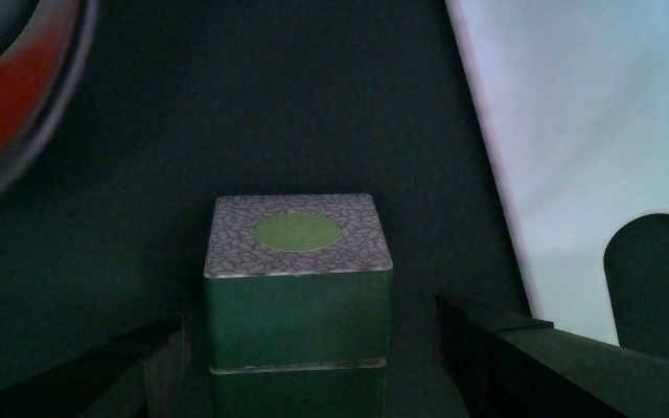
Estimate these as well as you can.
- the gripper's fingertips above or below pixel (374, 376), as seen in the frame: above
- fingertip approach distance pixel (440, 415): 0.02 metres
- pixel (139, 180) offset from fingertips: left: 0.04 metres / up: 0.03 metres / forward: 0.02 metres
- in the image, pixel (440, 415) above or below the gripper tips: below
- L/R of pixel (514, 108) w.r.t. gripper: right
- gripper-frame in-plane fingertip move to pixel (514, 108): right: 0.05 metres / up: 0.04 metres
